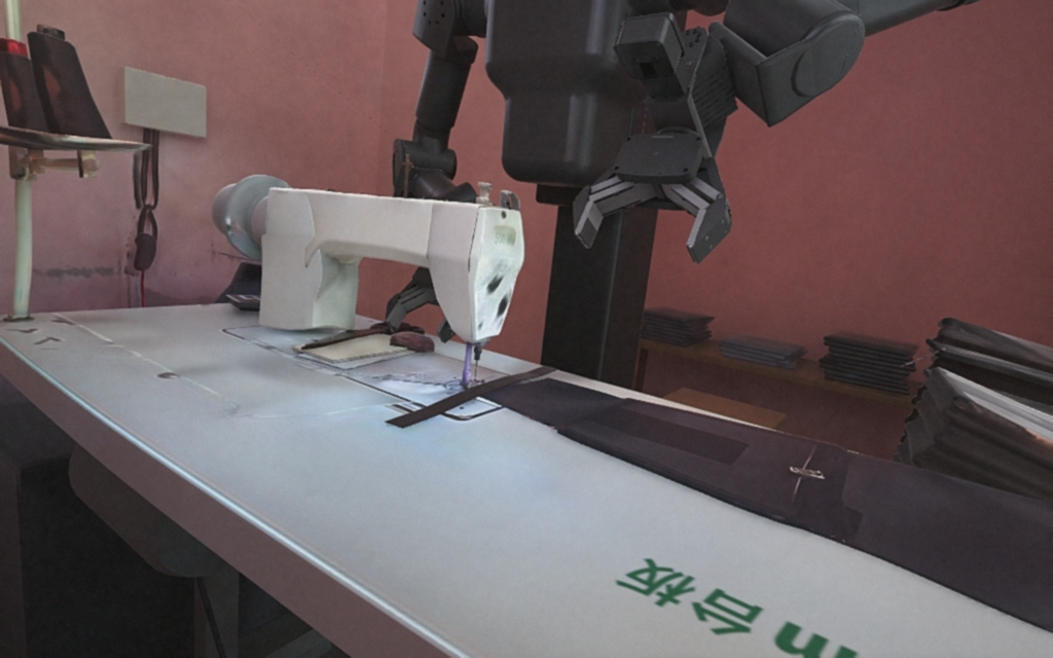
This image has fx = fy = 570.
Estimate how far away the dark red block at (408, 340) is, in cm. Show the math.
True size ~ 6.5 cm
Opposite edges: (391, 336), (434, 347)
Size in pixels = sqrt((434 - 391)**2 + (347 - 336)**2) = 44 px
Depth = focal length * true size / size in pixels = 570 * 6.5 / 44 = 84.2 cm
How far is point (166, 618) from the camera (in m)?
1.08
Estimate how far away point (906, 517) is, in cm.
46.3
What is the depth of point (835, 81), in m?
0.54
